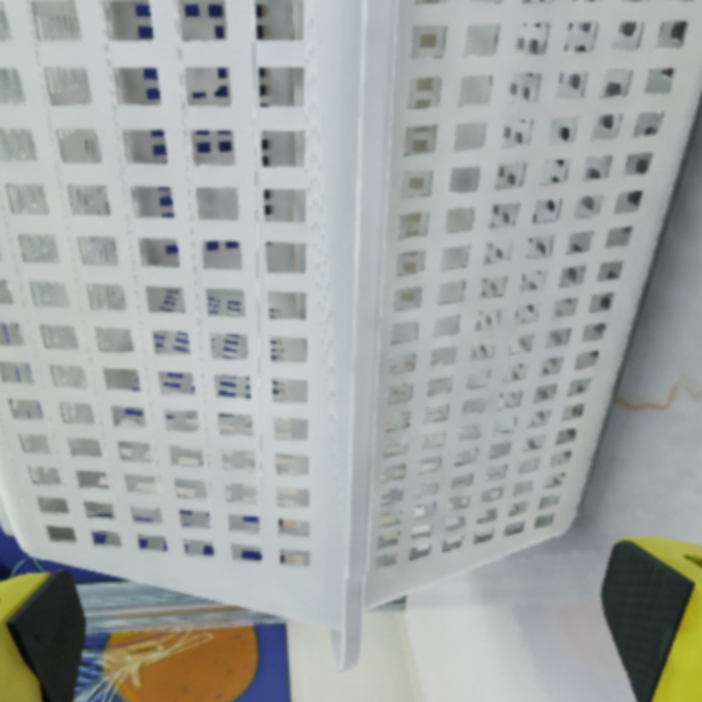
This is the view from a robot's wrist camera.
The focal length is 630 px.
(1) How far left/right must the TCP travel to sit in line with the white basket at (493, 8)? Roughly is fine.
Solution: Right 0.04 m
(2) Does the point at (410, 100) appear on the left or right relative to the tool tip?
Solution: Right
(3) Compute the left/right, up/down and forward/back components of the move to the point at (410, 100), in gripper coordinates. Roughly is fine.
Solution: Right 0.06 m; up 0.04 m; forward 0.32 m
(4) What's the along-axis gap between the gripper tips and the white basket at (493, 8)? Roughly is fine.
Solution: 0.10 m
